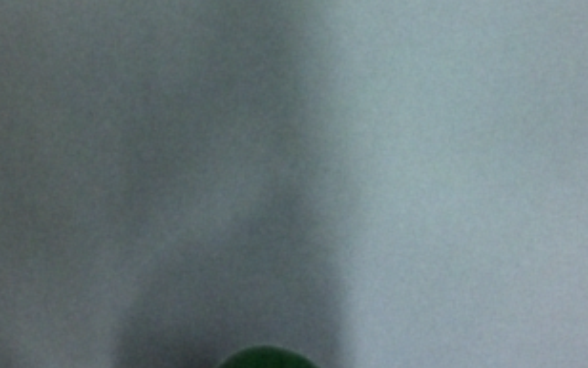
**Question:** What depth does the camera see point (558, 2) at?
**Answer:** 23.8 cm

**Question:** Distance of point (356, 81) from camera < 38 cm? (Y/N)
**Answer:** Y

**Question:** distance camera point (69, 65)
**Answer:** 13.7 cm

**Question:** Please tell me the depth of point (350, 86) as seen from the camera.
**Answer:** 18.7 cm

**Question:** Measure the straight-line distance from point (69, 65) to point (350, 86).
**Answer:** 6.9 cm

